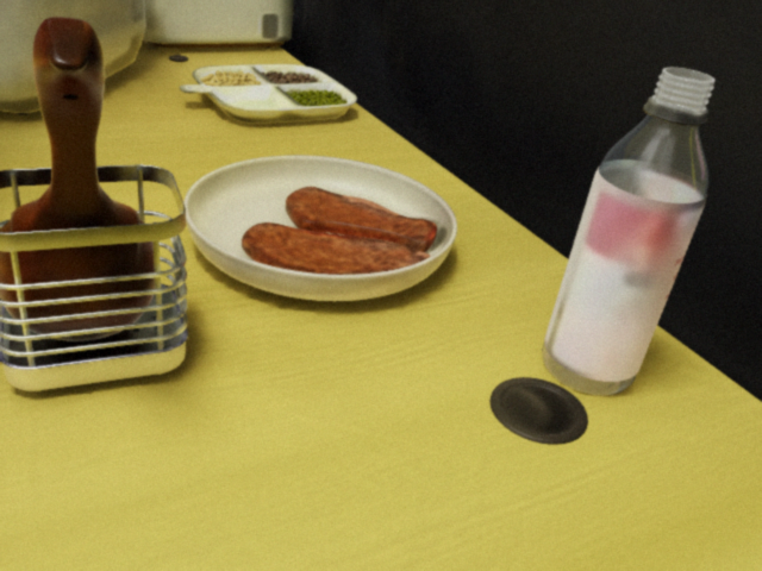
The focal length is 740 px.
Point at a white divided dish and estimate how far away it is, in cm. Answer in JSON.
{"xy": [268, 106], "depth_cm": 83.8}
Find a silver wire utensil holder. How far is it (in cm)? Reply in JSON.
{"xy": [45, 364], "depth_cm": 38.4}
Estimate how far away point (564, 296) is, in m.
0.441
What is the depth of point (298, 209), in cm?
58.5
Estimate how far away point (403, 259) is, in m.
0.537
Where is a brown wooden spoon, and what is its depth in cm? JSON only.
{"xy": [70, 63], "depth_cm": 25.6}
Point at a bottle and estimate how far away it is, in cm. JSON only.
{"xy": [638, 263], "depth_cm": 40.1}
